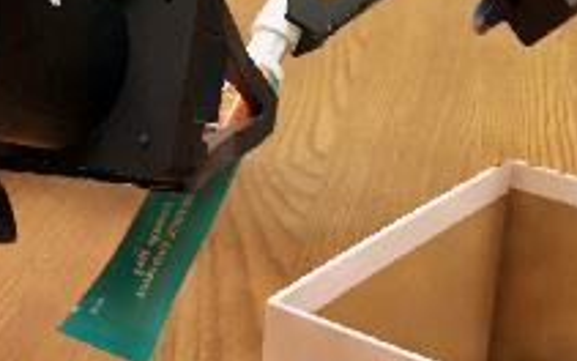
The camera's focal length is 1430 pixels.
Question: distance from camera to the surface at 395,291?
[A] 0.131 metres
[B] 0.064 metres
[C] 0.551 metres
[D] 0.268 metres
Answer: [C] 0.551 metres

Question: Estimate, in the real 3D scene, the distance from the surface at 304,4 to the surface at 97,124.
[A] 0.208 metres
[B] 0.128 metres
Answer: [B] 0.128 metres

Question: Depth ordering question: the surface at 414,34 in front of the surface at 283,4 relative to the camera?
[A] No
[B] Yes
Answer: [A] No

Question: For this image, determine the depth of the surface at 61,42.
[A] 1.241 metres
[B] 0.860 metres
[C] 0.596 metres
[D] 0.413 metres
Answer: [D] 0.413 metres

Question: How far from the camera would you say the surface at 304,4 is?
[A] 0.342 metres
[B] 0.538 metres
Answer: [B] 0.538 metres

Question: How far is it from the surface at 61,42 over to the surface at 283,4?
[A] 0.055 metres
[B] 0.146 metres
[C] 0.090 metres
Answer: [B] 0.146 metres

